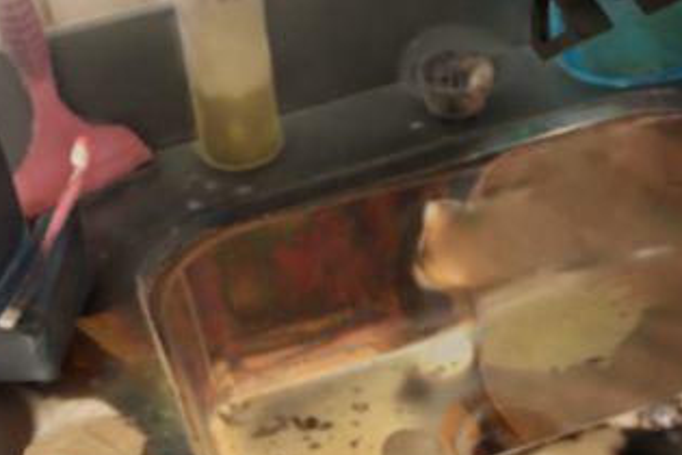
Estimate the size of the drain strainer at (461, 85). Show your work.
Real size ≈ 5.4 cm
Edges: (415, 85), (491, 85)
Apparent size = 491 - 415 = 76 px
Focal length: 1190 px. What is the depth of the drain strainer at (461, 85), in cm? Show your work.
Depth = focal length * real size / apparent size = 1190 * 5.4 / 76 = 84.6 cm
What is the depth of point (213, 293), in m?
0.86
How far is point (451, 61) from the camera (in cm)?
90.6
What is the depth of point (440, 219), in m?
0.89
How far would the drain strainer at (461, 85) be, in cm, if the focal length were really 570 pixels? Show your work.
Depth = focal length * real size / apparent size = 570 * 5.4 / 76 = 40.5 cm
